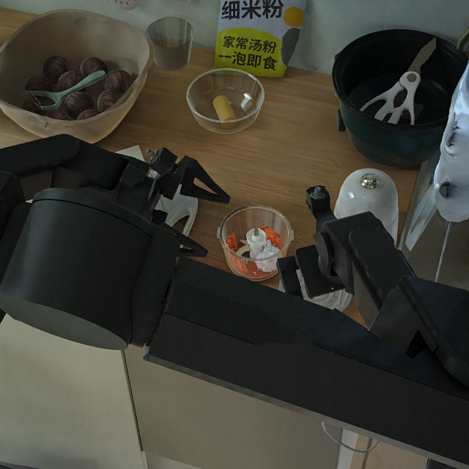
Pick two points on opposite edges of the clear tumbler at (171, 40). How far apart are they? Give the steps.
Physical size: about 9.2 cm
Edges: (165, 17), (180, 69)
Size in pixels = sqrt((180 - 165)^2 + (69 - 17)^2) = 54 px
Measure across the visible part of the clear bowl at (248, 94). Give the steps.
Physical size: about 12.2 cm
Edges: (187, 100), (263, 100)
Size in pixels = 263 - 187 = 76 px
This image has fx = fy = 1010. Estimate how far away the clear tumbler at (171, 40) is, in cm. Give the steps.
Distance = focal length * physical size / size in pixels = 1010 * 9.2 / 54 = 172.1 cm
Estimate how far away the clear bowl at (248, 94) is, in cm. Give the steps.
Distance = focal length * physical size / size in pixels = 1010 * 12.2 / 76 = 162.1 cm
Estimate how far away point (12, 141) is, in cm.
163.0
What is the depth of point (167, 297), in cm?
86.6
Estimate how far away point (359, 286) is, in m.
1.093
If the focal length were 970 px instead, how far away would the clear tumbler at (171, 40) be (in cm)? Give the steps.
Distance = focal length * physical size / size in pixels = 970 * 9.2 / 54 = 165.3 cm
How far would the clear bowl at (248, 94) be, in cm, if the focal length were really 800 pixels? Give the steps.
Distance = focal length * physical size / size in pixels = 800 * 12.2 / 76 = 128.4 cm
